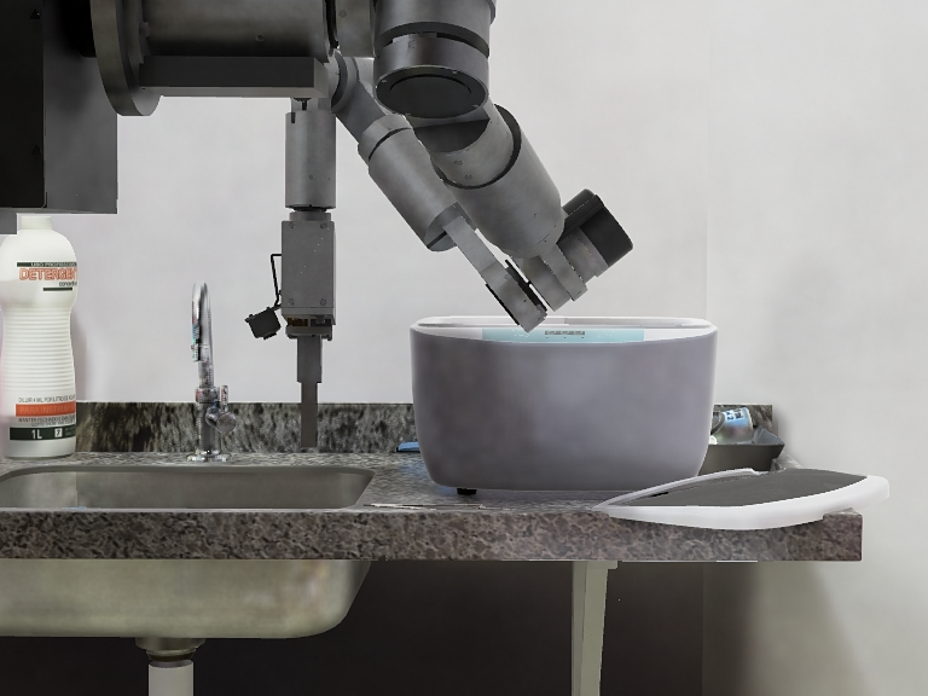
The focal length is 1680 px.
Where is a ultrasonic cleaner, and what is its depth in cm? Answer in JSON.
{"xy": [592, 413], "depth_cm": 151.2}
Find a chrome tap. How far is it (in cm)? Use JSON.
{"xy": [207, 433], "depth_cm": 180.6}
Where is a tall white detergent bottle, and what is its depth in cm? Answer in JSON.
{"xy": [28, 346], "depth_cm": 179.3}
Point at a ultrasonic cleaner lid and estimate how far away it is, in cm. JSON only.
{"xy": [728, 502], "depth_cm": 133.3}
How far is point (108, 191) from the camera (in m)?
1.156
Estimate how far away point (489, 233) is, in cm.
122.8
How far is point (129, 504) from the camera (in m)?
1.773
